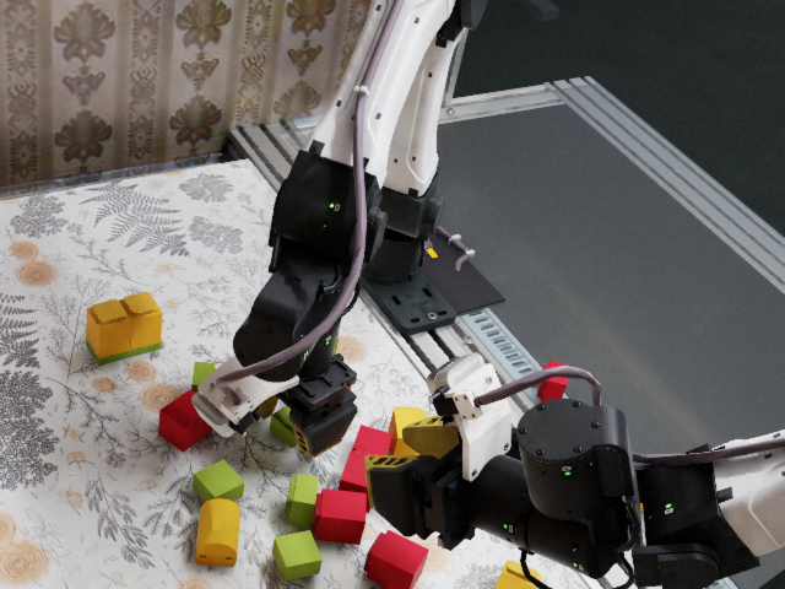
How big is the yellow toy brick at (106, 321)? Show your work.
Physical span: about 5.2 cm
Edge pixels: (101, 301), (114, 354)
Span in the image = sqrt((114 - 101)^2 + (354 - 301)^2) = 55 px
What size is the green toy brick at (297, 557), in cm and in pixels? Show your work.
Physical span: about 3.7 cm
Edge pixels: (291, 533), (302, 577)
Span in the image = sqrt((302 - 291)^2 + (577 - 533)^2) = 45 px
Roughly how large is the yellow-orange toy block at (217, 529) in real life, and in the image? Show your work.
Physical span: about 5.4 cm
Edge pixels: (215, 565), (220, 499)
Span in the image = sqrt((220 - 215)^2 + (565 - 499)^2) = 66 px
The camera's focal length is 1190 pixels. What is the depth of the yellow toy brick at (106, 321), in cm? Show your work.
Distance from the camera = focal length * physical span / span in the image = 1190 * 5.2 / 55 = 112.5 cm
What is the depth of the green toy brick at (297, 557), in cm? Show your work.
Distance from the camera = focal length * physical span / span in the image = 1190 * 3.7 / 45 = 97.8 cm
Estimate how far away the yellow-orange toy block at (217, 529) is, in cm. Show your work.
Distance from the camera = focal length * physical span / span in the image = 1190 * 5.4 / 66 = 97.4 cm
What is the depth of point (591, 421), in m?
0.77
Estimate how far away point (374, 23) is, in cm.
94.9
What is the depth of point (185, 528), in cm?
100.6
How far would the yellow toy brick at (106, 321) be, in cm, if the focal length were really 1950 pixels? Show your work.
Distance from the camera = focal length * physical span / span in the image = 1950 * 5.2 / 55 = 184.4 cm
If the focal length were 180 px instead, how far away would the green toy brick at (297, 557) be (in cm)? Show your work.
Distance from the camera = focal length * physical span / span in the image = 180 * 3.7 / 45 = 14.8 cm
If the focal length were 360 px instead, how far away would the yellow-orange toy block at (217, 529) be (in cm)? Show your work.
Distance from the camera = focal length * physical span / span in the image = 360 * 5.4 / 66 = 29.5 cm
